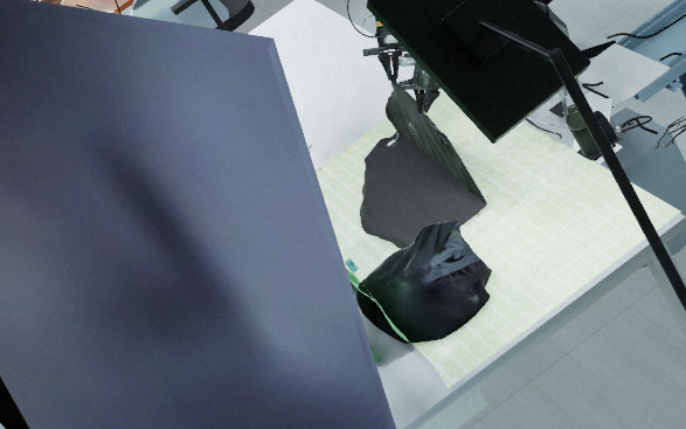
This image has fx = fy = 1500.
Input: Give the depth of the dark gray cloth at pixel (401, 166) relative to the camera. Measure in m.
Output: 4.34 meters.
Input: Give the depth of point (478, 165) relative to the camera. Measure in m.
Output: 4.15 meters.
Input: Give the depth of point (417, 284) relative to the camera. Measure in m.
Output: 3.60 meters.
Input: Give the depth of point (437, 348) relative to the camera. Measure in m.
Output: 3.56 meters.
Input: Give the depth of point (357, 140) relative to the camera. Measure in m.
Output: 4.67 meters.
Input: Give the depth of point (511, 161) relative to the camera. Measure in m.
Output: 4.08 meters.
